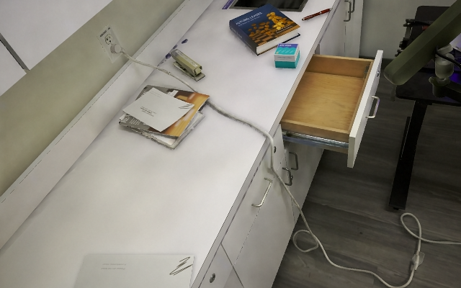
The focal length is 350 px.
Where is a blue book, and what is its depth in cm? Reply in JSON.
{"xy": [248, 26], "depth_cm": 141.0}
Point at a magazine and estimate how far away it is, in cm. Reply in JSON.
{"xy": [196, 97], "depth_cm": 122.0}
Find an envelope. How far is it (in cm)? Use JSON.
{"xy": [148, 109], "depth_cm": 122.1}
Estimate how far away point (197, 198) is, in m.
0.973
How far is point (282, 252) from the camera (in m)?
1.557
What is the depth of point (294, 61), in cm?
122.4
